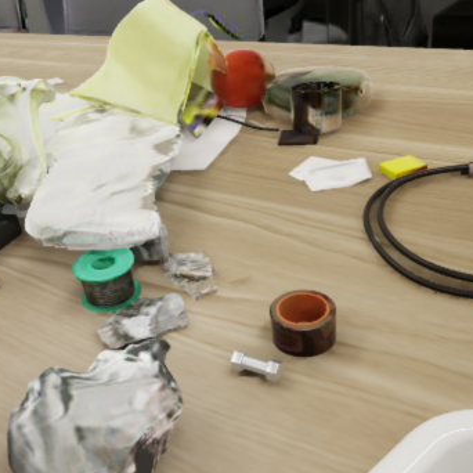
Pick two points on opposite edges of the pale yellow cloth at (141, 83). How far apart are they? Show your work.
Real size ≈ 10.7 cm
Edges: (106, 56), (182, 115)
Size in pixels = √((182 - 106)² + (115 - 56)²) = 96 px
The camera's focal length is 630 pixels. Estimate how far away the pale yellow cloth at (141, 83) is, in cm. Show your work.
Distance = focal length · real size / size in pixels = 630 · 10.7 / 96 = 70.2 cm
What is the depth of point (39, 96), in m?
0.574
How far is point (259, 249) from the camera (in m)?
0.533
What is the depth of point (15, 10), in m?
1.476
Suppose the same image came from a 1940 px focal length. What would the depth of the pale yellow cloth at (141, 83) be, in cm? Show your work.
Distance = focal length · real size / size in pixels = 1940 · 10.7 / 96 = 216.2 cm
